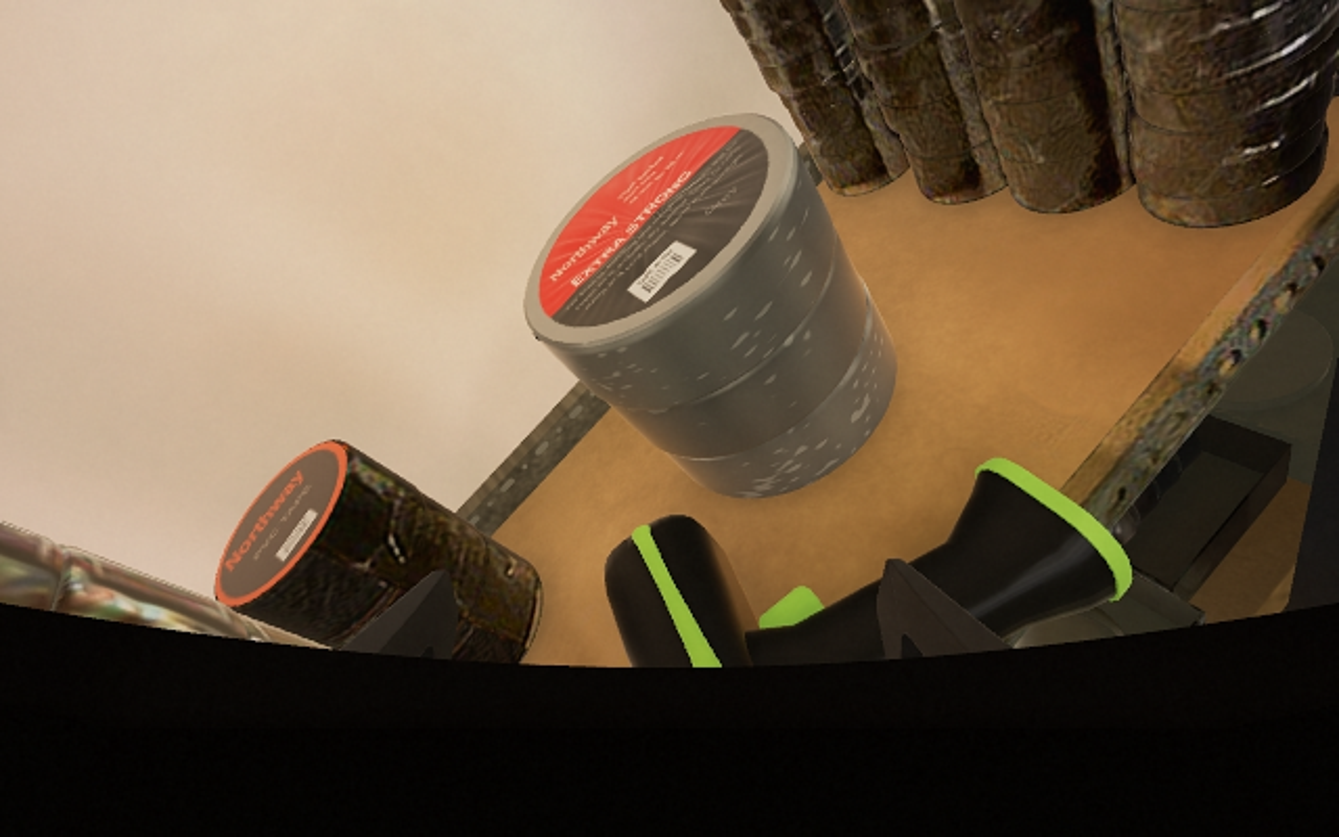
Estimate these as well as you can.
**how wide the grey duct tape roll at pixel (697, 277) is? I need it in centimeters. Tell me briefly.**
The grey duct tape roll at pixel (697, 277) measures 13.5 cm across.

